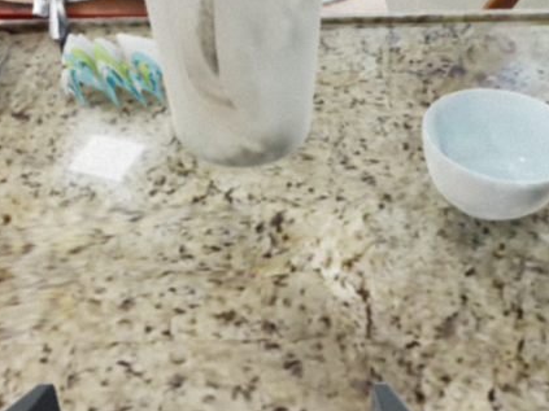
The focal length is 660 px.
I'm checking: the pale blue bowl seen at <475, 143> further than 33 inches from the camera? Reply YES or NO.
Answer: NO
depth check: the patterned cloth seen at <103, 69> vs point <235, 27>, which is farther
Answer: the patterned cloth seen at <103, 69>
Is point <357, 5> nearer to the point the photo was taken from than point <255, 43>? Reply YES or NO.
Answer: NO
What is the depth separation between point <212, 3> and point <212, 151>, the farther of the two in inches?
Answer: 6.5 inches
Point <210, 148> is it farther from camera than point <539, 189>? Reply YES or NO.
Answer: YES
What's the spatial distance between the patterned cloth seen at <103, 69> and the pale blue bowl seen at <475, 143> in inches?
Answer: 14.2 inches
